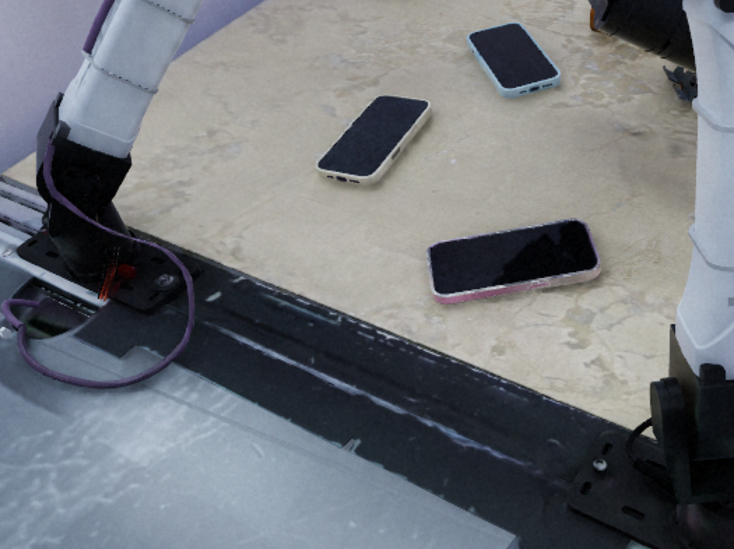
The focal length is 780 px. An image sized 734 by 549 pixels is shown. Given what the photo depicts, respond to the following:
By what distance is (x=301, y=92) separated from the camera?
992 mm

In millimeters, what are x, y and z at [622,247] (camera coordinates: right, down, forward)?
(233, -24, 686)

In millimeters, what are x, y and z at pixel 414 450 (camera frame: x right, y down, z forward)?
(36, 129, 569)

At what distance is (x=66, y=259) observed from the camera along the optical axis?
0.772 meters

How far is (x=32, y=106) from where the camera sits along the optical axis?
1.032 metres

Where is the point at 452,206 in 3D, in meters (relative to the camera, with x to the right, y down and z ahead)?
(0.087, -0.068, 0.776)

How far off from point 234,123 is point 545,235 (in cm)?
43.8

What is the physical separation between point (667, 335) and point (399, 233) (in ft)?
0.909

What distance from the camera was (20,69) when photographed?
1.007 meters

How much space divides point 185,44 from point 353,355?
69.7 cm

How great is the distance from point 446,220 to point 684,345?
38.4 cm

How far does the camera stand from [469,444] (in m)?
0.562

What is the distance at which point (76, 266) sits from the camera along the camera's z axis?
0.771 meters

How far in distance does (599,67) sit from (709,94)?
24.02 inches

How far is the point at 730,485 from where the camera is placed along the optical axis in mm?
412

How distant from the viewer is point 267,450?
1.963 feet

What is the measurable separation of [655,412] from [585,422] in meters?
0.134

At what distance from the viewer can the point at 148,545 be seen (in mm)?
561
